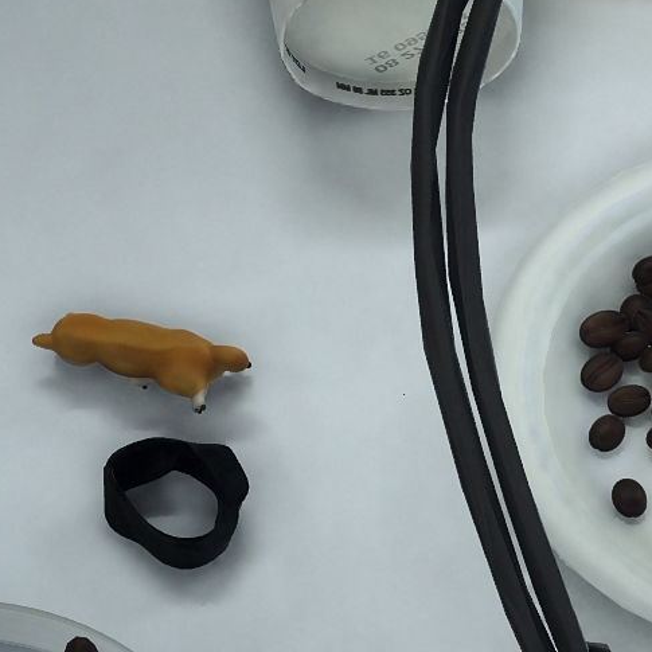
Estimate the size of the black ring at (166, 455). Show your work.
True size ≈ 3.2 cm
Edges: (103, 495), (239, 511)
Size in pixels = √((239 − 103)² + (511 − 495)²) = 137 px
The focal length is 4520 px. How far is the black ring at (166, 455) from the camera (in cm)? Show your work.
Distance = focal length × true size / size in pixels = 4520 × 3.2 / 137 = 105.6 cm
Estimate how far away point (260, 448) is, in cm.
104.7
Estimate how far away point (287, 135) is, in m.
1.11
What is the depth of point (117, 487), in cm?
102.2
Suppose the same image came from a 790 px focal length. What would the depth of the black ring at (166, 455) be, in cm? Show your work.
Distance = focal length × true size / size in pixels = 790 × 3.2 / 137 = 18.5 cm
